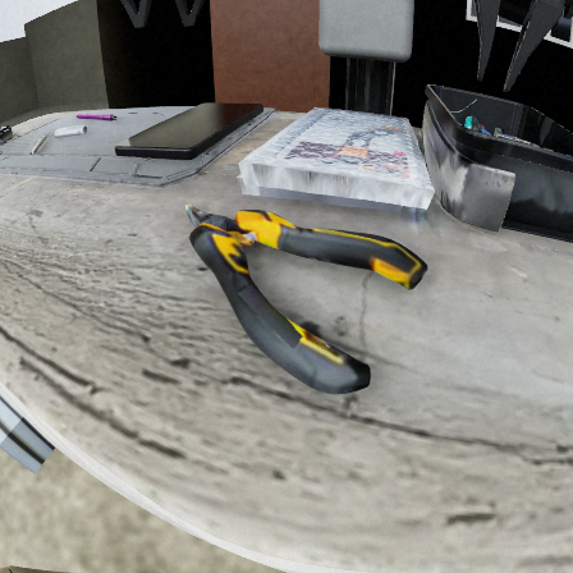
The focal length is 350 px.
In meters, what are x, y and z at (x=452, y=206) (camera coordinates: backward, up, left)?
(-0.165, 0.040, -0.088)

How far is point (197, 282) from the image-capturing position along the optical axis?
0.131 meters

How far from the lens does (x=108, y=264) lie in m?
0.138

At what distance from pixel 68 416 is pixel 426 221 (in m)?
0.176

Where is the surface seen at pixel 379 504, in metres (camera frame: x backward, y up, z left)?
(-0.070, -0.053, -0.022)

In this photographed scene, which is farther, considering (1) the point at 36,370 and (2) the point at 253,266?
(2) the point at 253,266

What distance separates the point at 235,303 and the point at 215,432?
4.0 centimetres

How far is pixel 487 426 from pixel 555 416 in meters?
0.027

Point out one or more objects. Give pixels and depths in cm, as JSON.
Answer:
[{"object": "black smartphone", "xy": [201, 131], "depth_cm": 25.3}, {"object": "black tray", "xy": [536, 183], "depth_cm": 14.3}, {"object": "grey work mat", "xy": [92, 147], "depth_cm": 26.3}]

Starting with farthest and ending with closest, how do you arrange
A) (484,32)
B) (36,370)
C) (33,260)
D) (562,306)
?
1. (484,32)
2. (33,260)
3. (562,306)
4. (36,370)

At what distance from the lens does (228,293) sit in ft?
0.363

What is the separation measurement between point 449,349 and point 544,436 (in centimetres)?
4.4

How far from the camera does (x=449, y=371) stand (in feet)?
0.325

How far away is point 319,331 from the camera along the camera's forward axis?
0.371 ft

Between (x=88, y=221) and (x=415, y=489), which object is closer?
(x=415, y=489)

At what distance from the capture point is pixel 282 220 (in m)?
0.138

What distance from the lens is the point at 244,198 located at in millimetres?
184

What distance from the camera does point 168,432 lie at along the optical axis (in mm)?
84
